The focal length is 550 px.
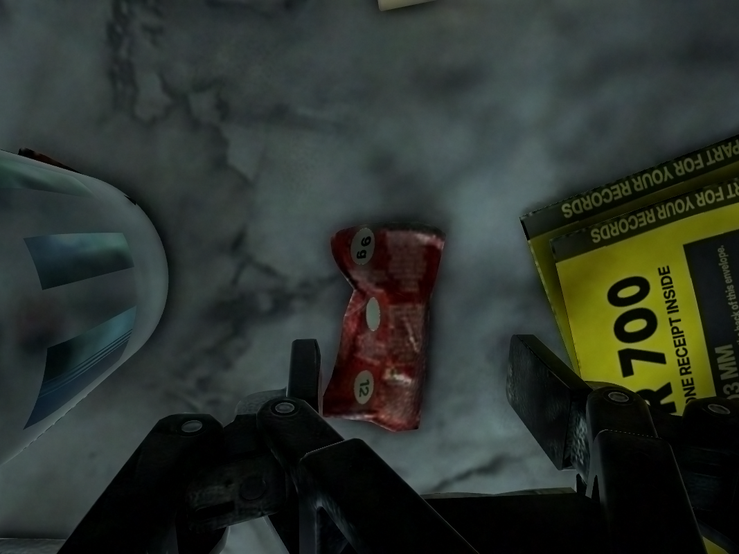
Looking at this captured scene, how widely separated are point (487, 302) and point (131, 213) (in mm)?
113

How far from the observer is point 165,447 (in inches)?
3.93

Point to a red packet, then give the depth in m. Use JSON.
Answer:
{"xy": [405, 256], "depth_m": 0.171}

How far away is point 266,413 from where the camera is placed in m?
0.112

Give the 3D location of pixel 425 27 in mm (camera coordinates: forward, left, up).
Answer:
(169, -17, 76)

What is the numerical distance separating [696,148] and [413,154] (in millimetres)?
86

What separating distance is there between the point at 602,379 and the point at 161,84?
168 millimetres

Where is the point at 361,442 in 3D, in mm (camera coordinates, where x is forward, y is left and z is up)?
(96, 1, -29)

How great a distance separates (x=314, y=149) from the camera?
0.569 feet

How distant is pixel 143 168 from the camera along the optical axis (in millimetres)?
174

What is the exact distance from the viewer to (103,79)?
171 millimetres

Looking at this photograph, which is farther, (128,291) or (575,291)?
(575,291)

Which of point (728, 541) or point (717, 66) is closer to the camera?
point (728, 541)

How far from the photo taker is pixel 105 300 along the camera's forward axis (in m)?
0.125

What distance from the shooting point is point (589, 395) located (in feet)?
0.411

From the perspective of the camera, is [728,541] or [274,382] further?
[274,382]

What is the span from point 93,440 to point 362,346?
3.90 inches

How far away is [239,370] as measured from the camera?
0.182 meters
